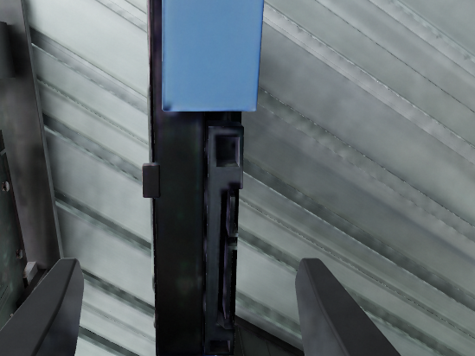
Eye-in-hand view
**Question:** To grab the spot at pixel 62,11, do I steer left or right?
[A] left
[B] right
**Answer:** A

**Question:** Given the gripper's current pointing direction, how far ahead of the fingertips is the hard drive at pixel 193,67?
[A] 4cm
[B] 2cm
**Answer:** B

